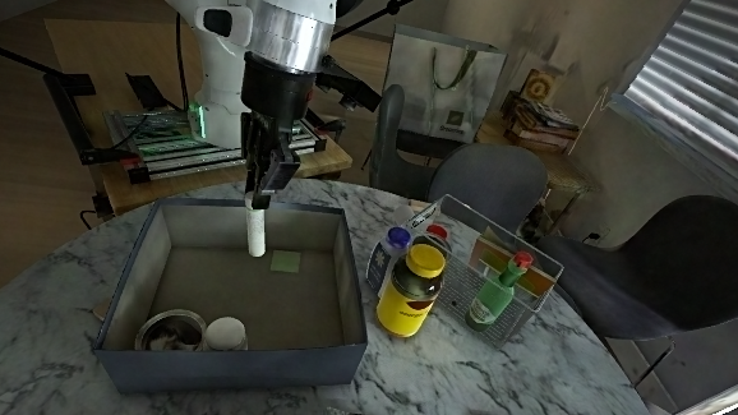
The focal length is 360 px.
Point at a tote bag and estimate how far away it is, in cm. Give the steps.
Position in the image: (456, 104)
Edge pixels: (385, 74), (491, 98)
Apparent span = sqrt((491 - 385)**2 + (98 - 74)**2) = 109 px
Physical span ~ 52.8 cm
Depth = focal length * physical span / apparent span = 360 * 52.8 / 109 = 174.4 cm
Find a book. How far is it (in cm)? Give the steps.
Position in the image: (525, 141)
Edge pixels: (503, 135), (564, 153)
Apparent span = sqrt((564 - 503)**2 + (153 - 135)**2) = 64 px
Physical span ~ 35.8 cm
Depth = focal length * physical span / apparent span = 360 * 35.8 / 64 = 201.4 cm
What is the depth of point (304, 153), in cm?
102.6
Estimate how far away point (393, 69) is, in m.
1.616
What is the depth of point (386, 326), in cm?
59.8
